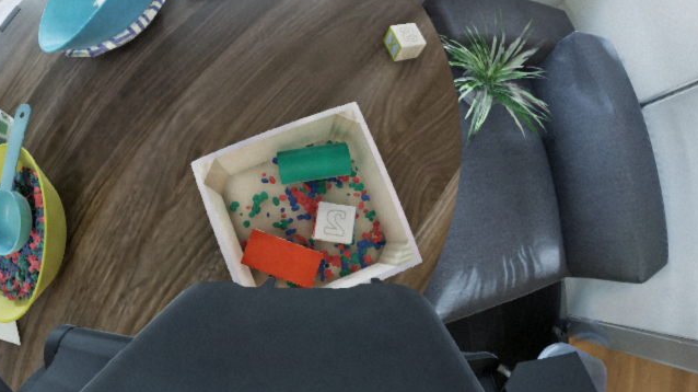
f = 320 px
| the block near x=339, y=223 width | 32 mm. |
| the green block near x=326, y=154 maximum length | 58 mm. |
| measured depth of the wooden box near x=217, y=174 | 235 mm. |
